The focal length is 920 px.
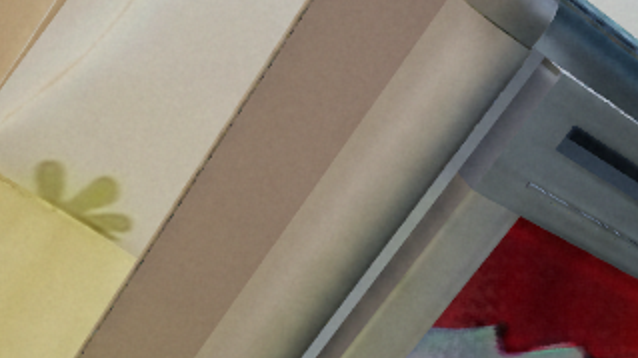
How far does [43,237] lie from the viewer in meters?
0.554

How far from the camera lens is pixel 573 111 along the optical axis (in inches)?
7.58

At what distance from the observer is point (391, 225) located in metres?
0.208

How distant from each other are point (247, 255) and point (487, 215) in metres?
0.067

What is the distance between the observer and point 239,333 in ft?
0.727

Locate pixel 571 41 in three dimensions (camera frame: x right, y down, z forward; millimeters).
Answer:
(55, -30, 199)

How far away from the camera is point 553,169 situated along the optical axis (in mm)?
199

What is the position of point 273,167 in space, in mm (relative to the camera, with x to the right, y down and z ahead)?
(-12, -3, 245)

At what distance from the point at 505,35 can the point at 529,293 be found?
0.065 metres

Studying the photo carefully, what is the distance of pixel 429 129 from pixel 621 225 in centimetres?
5.4

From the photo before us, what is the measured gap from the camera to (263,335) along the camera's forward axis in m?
0.218

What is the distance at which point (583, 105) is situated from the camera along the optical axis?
0.192 m

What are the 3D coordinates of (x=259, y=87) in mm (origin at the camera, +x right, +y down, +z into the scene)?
(-18, -27, 277)

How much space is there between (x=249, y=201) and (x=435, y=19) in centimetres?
7.5

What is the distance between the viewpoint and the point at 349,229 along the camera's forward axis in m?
0.208

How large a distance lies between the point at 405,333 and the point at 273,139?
2.77 inches

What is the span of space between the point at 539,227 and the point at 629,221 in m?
0.023

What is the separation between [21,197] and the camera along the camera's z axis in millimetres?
578
